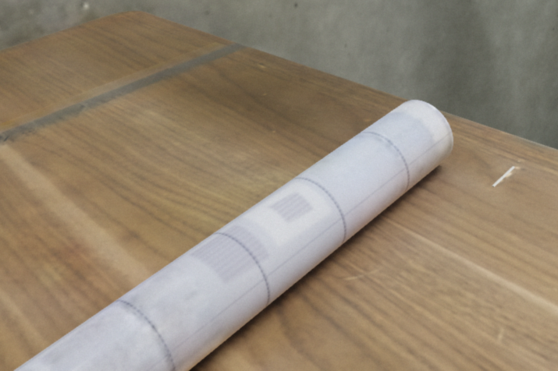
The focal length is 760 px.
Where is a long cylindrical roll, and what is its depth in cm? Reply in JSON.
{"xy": [259, 249], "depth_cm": 31.2}
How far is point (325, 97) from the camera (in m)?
0.528
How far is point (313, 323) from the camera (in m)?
0.317
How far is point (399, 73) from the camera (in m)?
1.099
